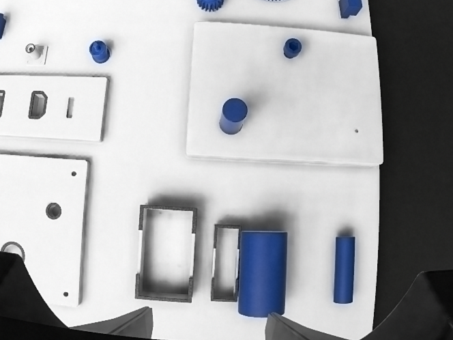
> What's the distance from the claw tips to the blue rod at x=237, y=113?
I estimate 143 mm.
> The large blue cylinder at x=256, y=287 sideways from the fingers: how far?
29 mm right, roughly.
> how much to nudge the hand left or right for the long thin blue rod at x=342, y=268
94 mm right.
> Please find the distance between the small blue gear at x=210, y=1 and the gripper's fingertips.
roughly 247 mm
> How far must I translate sideways so my jaws align with the spot at x=136, y=11?
69 mm left, more or less.
